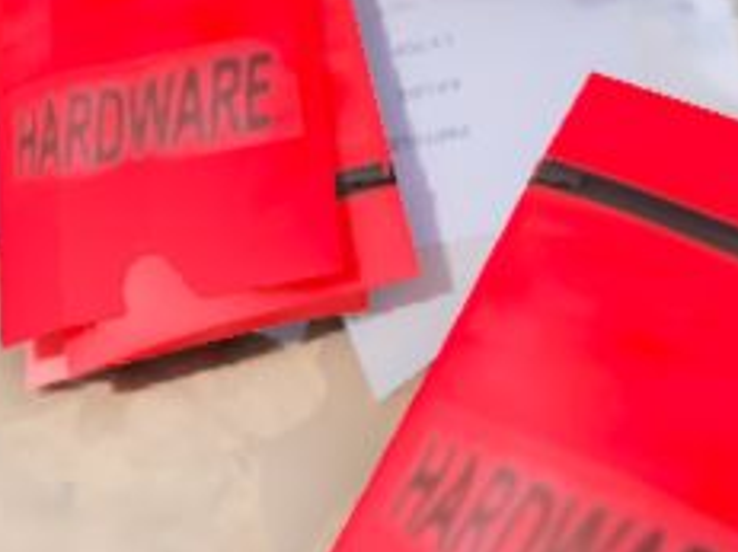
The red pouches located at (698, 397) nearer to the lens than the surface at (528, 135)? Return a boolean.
True
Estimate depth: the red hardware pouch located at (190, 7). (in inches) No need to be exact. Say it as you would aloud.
Sixteen inches
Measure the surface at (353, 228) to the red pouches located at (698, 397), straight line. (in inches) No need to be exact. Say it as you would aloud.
Five inches
